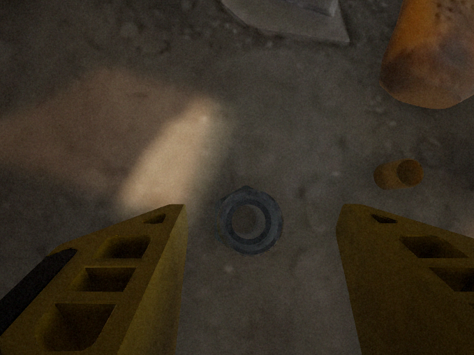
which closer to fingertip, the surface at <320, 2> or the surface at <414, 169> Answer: The surface at <414, 169>
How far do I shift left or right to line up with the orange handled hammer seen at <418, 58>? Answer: 5.9 cm to the right
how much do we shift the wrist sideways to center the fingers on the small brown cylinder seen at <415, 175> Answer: 6.3 cm to the right
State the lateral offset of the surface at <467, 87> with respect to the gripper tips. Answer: 8.0 cm to the right
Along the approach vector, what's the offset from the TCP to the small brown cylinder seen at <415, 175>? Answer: About 2.5 cm
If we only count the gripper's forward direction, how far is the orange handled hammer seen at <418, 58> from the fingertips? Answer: About 4.6 cm
